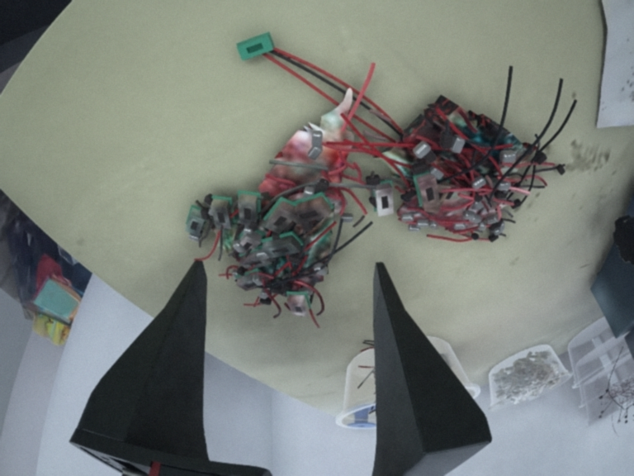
the depth at point (248,98) in inches?
Answer: 4.3 inches
Give me the range from the camera to point (248,121). I need it in inches.
Answer: 4.6 inches
I want to know how far the clear container at (530,364) is from the camera. I need it in inches.
Answer: 12.4 inches
Is point (590,220) more in the foreground than point (541,87)?
Answer: no
Point (239,38) and point (130,264): which of them is farther from the lens?
Answer: point (130,264)
